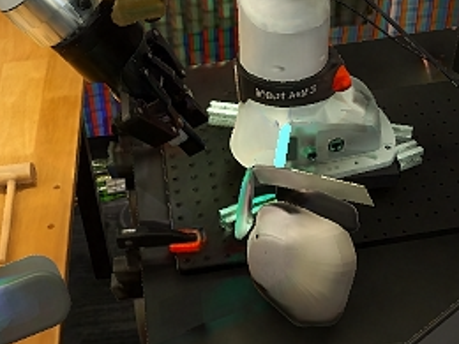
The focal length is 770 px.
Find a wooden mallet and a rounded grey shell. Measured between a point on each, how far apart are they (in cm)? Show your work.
Wooden mallet: pixel (11, 172), depth ≈ 111.1 cm
Rounded grey shell: pixel (300, 224), depth ≈ 80.3 cm
Offset in the image plane ≈ 40.1 cm
Depth offset = 111.1 − 80.3 = 30.8 cm
Total distance = √(offset in the image plane² + depth offset²) = √(40.1² + 30.8²) = 50.6 cm
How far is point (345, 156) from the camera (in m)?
1.009
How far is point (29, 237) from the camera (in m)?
1.057
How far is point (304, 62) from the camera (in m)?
0.906
